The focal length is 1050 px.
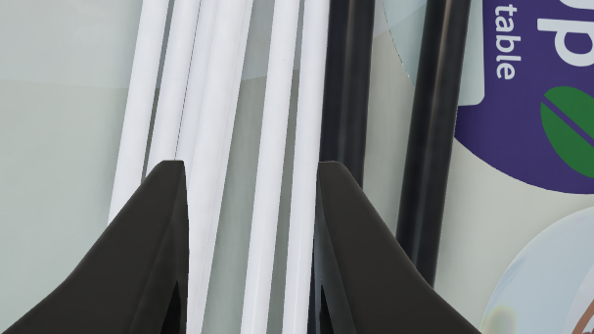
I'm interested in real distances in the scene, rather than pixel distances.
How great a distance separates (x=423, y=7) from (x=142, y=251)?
185 millimetres

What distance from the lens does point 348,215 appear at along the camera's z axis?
0.108 meters

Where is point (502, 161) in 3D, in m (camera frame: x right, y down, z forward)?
(0.054, -0.002, 0.276)

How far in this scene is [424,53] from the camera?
26.3cm

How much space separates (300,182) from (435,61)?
46 millimetres

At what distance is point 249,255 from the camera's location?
24.9 cm

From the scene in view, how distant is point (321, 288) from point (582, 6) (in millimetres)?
193

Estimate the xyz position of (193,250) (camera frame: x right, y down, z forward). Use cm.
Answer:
(-2.3, 1.9, 23.7)

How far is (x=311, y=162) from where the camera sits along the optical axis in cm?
25.2

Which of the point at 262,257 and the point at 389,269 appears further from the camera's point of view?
the point at 262,257

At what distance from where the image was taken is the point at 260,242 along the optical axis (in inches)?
9.72

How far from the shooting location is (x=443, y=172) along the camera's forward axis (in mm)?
258

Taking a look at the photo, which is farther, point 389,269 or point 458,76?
point 458,76

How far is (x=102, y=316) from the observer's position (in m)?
0.087

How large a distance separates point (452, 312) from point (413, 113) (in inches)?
6.94

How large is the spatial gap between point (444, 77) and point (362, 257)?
0.167m

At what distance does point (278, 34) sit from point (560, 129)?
84 mm

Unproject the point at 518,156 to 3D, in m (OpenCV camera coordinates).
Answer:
(0.058, -0.003, 0.277)

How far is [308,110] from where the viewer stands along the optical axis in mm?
253

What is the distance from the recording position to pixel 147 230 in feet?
0.340
